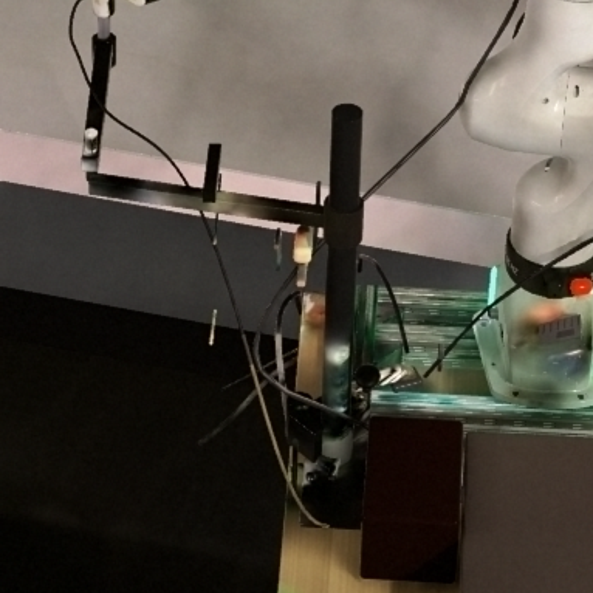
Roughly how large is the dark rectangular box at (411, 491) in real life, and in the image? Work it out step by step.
Physical span ~ 19.6 cm
Edges: (407, 580), (416, 418)
Span in pixels = sqrt((416 - 407)**2 + (580 - 418)**2) = 162 px
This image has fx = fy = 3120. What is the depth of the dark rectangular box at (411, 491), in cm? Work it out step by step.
Distance = focal length * physical span / span in pixels = 3120 * 19.6 / 162 = 377.5 cm
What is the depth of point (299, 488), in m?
3.718
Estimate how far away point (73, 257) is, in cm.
527.7
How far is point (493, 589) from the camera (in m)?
3.478
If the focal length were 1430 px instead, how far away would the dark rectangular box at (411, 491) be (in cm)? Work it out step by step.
Distance = focal length * physical span / span in pixels = 1430 * 19.6 / 162 = 173.0 cm
